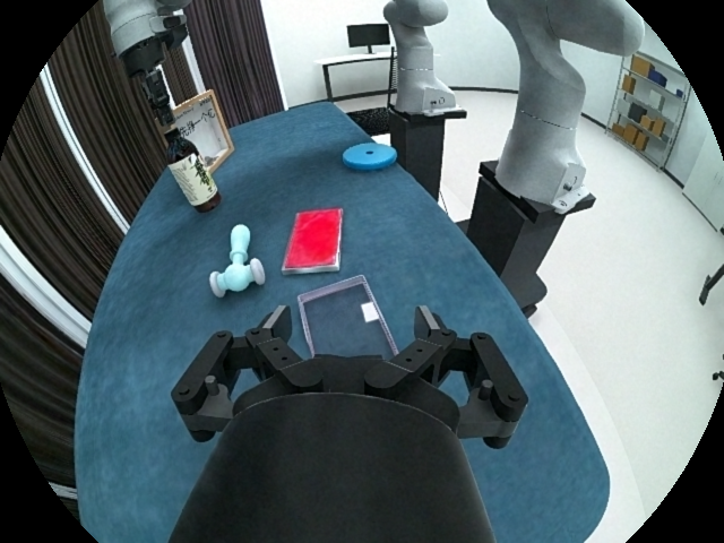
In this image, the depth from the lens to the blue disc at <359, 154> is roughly 51 centimeters.
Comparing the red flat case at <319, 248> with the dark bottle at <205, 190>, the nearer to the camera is the red flat case.
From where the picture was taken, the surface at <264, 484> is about 3 centimeters away.
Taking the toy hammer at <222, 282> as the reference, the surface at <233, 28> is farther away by 61 centimeters.
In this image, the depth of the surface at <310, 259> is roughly 34 centimeters.
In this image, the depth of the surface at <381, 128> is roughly 130 centimeters.
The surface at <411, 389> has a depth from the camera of 9 centimeters.
